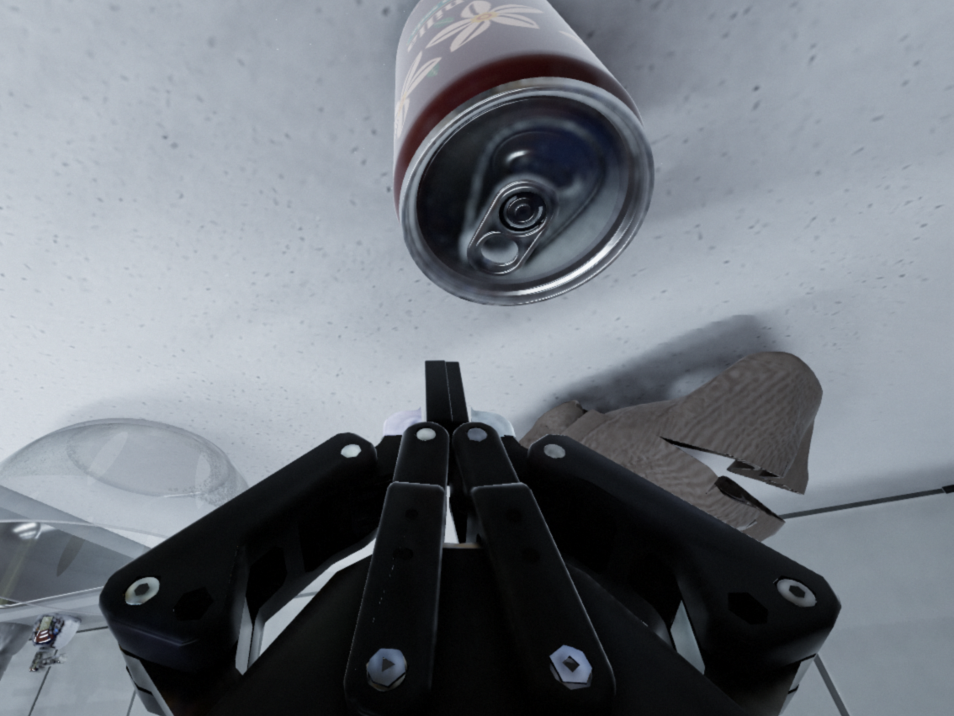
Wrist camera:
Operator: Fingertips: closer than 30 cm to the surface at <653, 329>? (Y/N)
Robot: Y
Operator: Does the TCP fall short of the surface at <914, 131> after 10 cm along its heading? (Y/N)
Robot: N
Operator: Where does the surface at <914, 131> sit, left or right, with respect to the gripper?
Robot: Confirmed: right.
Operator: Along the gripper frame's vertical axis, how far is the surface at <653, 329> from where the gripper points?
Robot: The gripper should go 3.2 cm down.
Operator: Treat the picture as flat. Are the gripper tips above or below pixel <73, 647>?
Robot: The gripper tips appear above pixel <73, 647> in the picture.
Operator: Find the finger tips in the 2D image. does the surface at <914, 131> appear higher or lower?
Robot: The surface at <914, 131> is higher in the 2D image.
